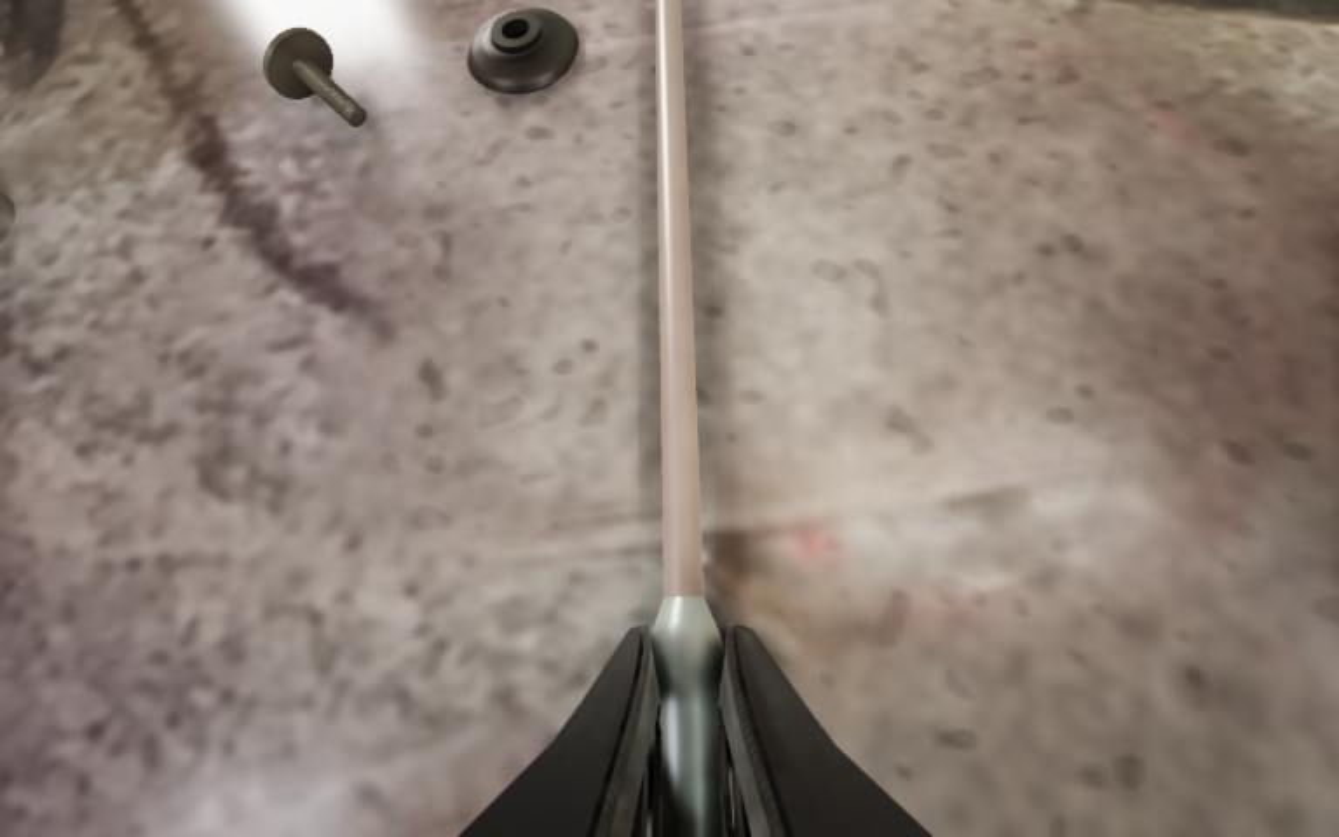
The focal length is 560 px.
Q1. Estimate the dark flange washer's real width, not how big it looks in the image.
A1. about 3.1 centimetres

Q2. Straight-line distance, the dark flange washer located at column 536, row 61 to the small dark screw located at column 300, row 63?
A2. about 6.3 centimetres

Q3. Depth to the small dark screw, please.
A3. about 15.0 centimetres

